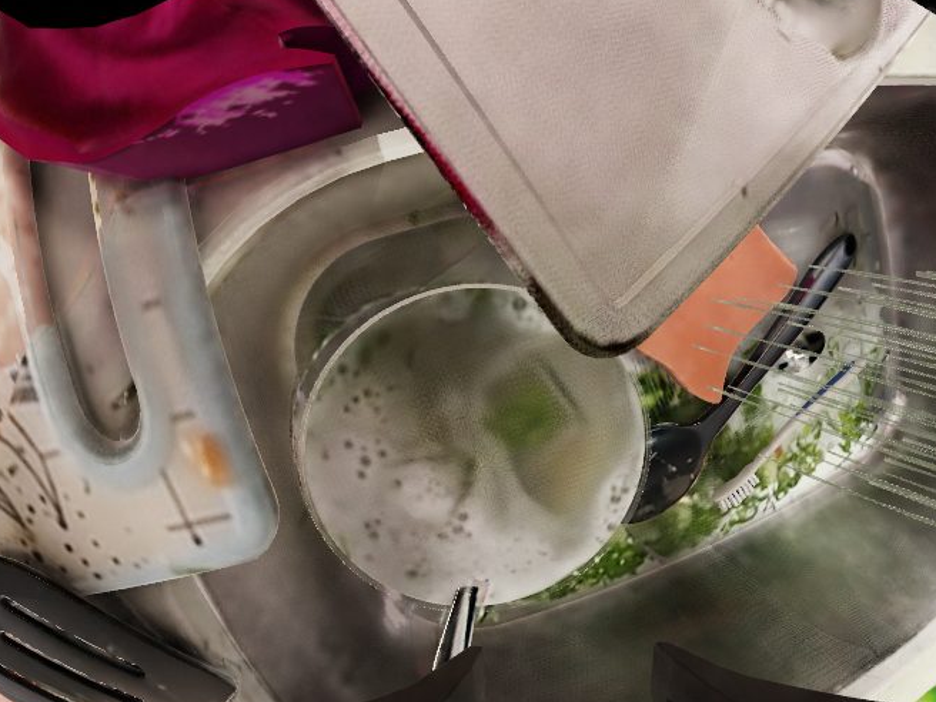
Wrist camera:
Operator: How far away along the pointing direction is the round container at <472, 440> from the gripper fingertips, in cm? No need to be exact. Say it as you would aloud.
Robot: fourteen centimetres
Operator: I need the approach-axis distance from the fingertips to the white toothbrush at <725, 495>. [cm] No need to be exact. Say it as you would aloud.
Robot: twenty-four centimetres
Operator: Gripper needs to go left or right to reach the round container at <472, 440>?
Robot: left
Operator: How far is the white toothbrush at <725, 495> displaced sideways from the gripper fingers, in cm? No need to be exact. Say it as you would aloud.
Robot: right: twelve centimetres
